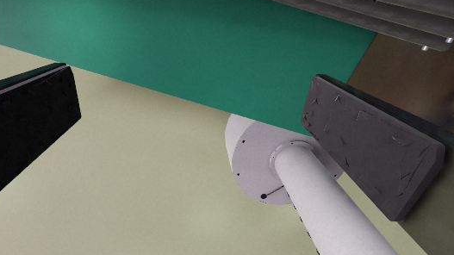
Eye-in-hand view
To grasp the spot at (181,55), the jaws have to slide left.
The fingertips would draw level with the spot at (181,55) after a forward move of 17.6 cm.
